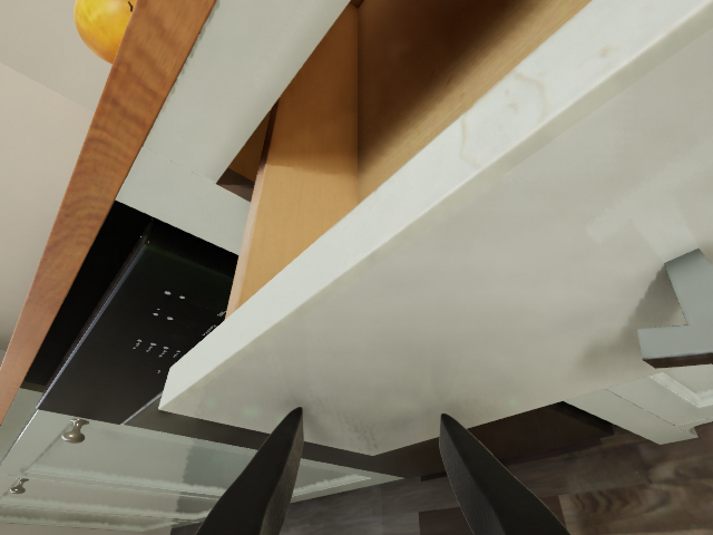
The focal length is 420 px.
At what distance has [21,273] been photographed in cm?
154.4

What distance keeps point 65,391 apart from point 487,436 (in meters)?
0.617

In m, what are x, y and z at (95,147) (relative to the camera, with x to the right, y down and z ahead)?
(-0.151, -0.069, 0.242)

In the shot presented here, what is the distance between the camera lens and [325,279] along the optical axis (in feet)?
0.349

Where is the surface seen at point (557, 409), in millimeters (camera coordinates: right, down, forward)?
(283, 200, 588)

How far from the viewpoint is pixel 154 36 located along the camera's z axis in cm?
19.3

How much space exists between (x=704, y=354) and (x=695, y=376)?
1.853 feet

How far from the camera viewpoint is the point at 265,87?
0.213 metres

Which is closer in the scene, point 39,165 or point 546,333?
point 546,333

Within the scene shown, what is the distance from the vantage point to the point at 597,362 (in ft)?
0.463

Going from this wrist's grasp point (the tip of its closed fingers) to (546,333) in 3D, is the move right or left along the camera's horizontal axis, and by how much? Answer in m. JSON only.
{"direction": "right", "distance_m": 0.049}

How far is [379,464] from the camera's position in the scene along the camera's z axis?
84.7 cm

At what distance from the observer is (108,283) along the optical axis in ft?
1.335

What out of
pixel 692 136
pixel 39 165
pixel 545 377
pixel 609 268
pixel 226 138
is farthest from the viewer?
pixel 39 165

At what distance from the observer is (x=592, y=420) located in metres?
0.644

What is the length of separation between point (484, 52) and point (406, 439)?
234 millimetres

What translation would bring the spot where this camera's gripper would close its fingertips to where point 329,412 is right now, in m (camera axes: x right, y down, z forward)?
(-0.020, -0.003, 0.007)

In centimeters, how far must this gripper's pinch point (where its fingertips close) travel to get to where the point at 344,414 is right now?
1.5

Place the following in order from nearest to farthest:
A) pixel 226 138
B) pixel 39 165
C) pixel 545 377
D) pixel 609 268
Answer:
pixel 609 268 → pixel 545 377 → pixel 226 138 → pixel 39 165

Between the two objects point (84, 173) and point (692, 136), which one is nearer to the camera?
point (692, 136)

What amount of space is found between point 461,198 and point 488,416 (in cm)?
13.6

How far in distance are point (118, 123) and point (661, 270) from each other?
254 mm

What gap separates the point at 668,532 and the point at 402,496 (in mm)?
600

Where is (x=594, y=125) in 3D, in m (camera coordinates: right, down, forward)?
(0.039, -0.023, 0.069)

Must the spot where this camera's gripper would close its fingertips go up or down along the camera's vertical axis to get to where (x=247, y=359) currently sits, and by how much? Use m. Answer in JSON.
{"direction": "up", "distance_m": 0.036}

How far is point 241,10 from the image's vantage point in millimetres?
185

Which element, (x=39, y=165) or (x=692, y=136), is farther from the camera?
(x=39, y=165)
